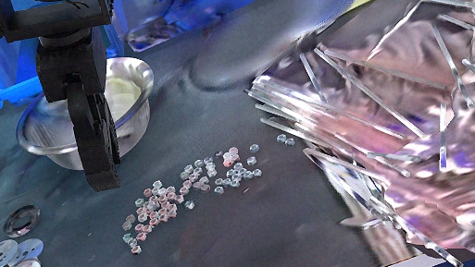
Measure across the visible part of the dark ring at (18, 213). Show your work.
True size: about 4.6 cm
Opposite edges: (4, 232), (38, 209)
Size in pixels = sqrt((38 - 4)^2 + (232 - 209)^2) = 41 px
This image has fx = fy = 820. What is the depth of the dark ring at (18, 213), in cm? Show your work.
Depth = focal length * true size / size in pixels = 820 * 4.6 / 41 = 92.0 cm
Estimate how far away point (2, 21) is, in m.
0.73
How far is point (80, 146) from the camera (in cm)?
78.5
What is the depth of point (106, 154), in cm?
79.3
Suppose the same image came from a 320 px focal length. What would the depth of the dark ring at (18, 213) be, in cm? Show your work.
Depth = focal length * true size / size in pixels = 320 * 4.6 / 41 = 35.9 cm
